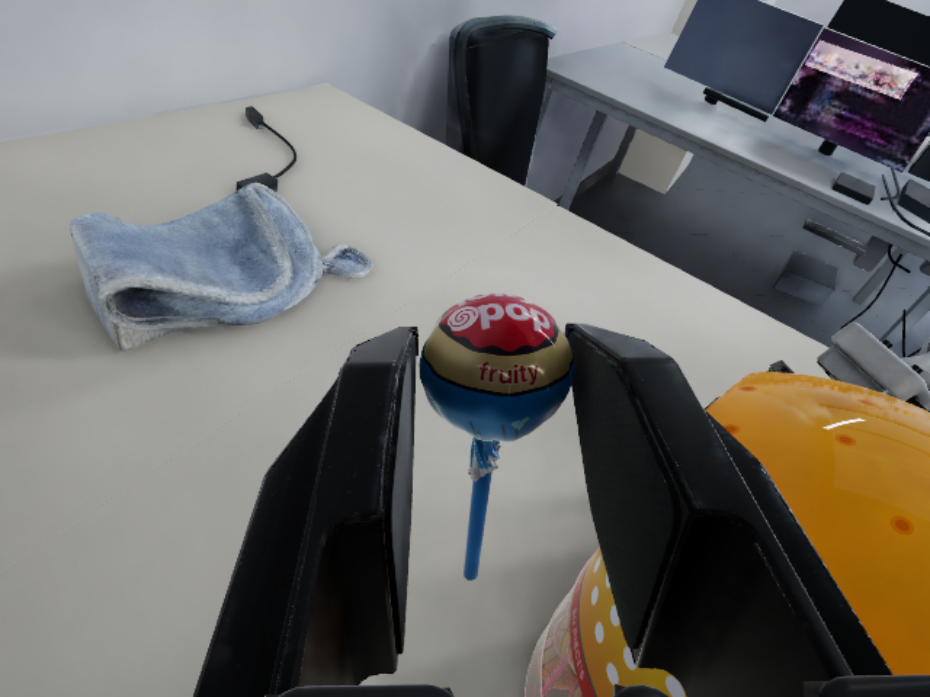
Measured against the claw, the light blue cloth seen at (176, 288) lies left.
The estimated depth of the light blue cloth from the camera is 39.5 centimetres.
